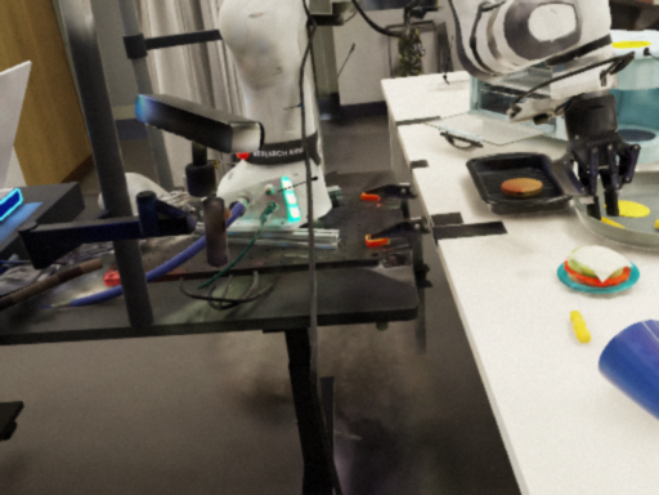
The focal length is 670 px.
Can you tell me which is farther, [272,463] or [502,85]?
[272,463]

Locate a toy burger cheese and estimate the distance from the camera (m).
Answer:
(604,268), 0.825 m

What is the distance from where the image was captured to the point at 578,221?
1.028 metres

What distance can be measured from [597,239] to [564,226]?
6.3cm

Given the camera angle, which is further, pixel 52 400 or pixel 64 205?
pixel 52 400

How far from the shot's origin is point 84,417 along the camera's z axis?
1.924m

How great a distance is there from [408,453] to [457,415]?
0.188 metres

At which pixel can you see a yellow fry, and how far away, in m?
[586,337], 0.734 m

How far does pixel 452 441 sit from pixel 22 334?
109.3 centimetres

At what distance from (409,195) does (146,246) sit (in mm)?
490

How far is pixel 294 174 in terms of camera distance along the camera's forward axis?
110.6cm

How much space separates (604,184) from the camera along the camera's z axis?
985mm

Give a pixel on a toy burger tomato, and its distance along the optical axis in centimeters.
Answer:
(622, 279), 82.7 centimeters

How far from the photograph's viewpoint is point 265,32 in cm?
94.5

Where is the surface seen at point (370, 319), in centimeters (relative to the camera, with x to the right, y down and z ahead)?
(5.7, 10.1, 93.9)

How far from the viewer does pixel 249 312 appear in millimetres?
962

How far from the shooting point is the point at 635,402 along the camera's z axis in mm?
619

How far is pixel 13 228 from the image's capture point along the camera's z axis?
119.0cm

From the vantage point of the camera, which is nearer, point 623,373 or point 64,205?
point 623,373

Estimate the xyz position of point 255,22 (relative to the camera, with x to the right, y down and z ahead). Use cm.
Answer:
(-10.4, -31.5, 93.5)

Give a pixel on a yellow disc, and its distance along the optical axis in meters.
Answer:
(642,210), 1.014 meters
